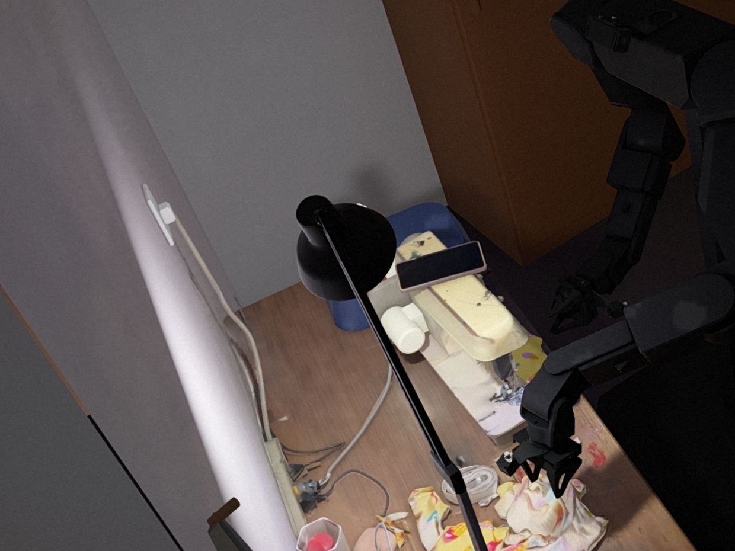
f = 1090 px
Along the viewing direction, how far away is the yellow fabric scrap at (424, 506)?
200 centimetres
Along the viewing direction, how far away is the beige power strip at (274, 449)?
220 centimetres
Along the viewing direction, how far away is the black phone at (459, 261)?
208 centimetres
Along the viewing direction, how far away is the dark plug at (295, 475)?
217 centimetres
Along the viewing direction, how far away is pixel (700, 209)?
223 centimetres
Along the viewing direction, how far away is the small fabric scrap at (398, 532)?
200 centimetres
How far from the camera would you say pixel (437, 336) is?
223 centimetres
Work out how far pixel (716, 79) is from the camera's viewpoint.
172 centimetres
